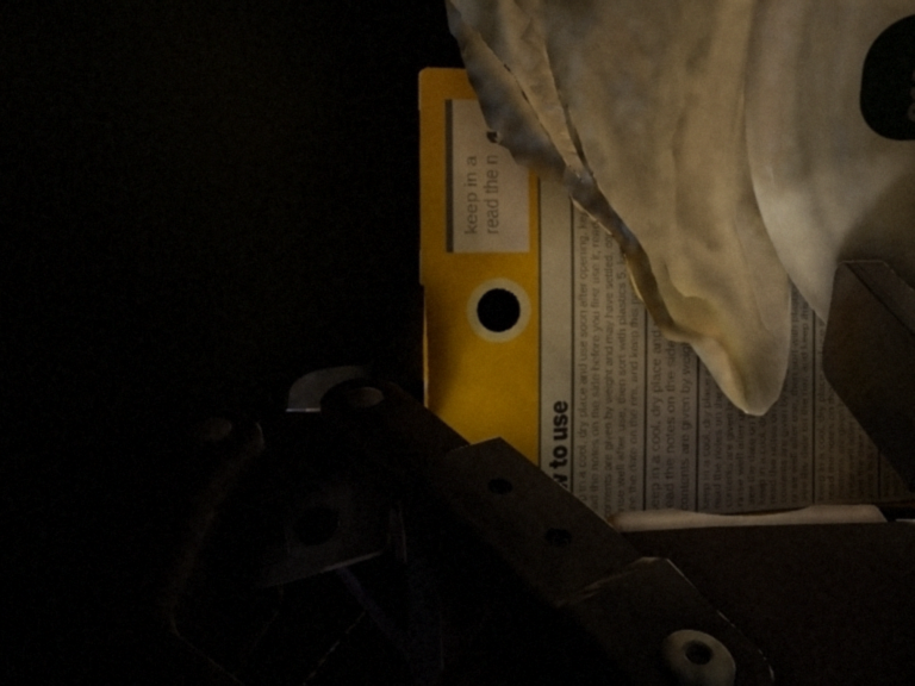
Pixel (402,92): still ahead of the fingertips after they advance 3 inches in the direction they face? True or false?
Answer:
False.
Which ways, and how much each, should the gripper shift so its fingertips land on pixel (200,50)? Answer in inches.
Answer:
3 inches to the left, 2 inches up and 0 inches forward.
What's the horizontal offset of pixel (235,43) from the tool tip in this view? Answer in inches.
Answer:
3 inches to the left.
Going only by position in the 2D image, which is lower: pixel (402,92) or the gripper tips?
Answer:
The gripper tips.
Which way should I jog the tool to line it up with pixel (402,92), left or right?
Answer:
Left.
